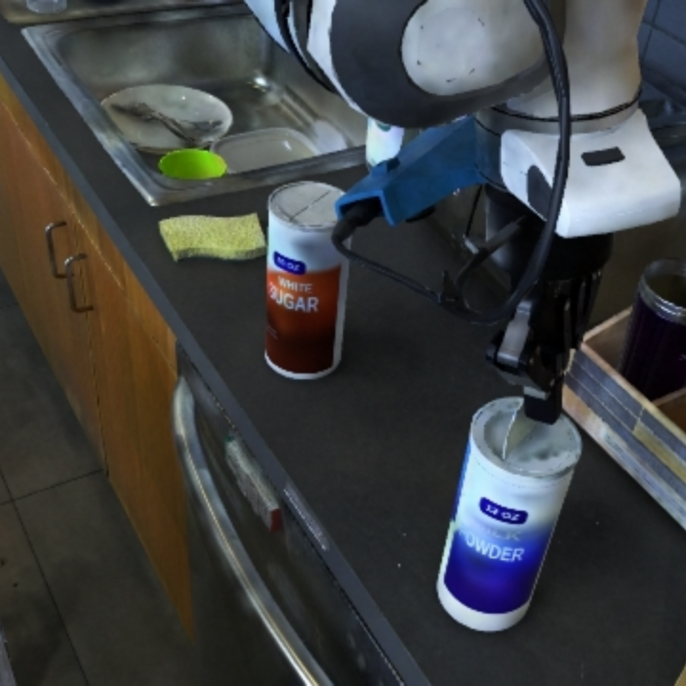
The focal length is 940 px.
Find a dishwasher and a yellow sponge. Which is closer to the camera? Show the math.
Dishwasher: pixel (252, 584), depth ~ 83.1 cm
Yellow sponge: pixel (241, 235), depth ~ 107.6 cm
Compare the depths: 83.1 < 107.6
Closer: dishwasher
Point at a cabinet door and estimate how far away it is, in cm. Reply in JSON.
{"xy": [40, 231], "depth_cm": 162.4}
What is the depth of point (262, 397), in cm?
90.1
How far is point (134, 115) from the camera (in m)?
1.496
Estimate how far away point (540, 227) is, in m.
0.511
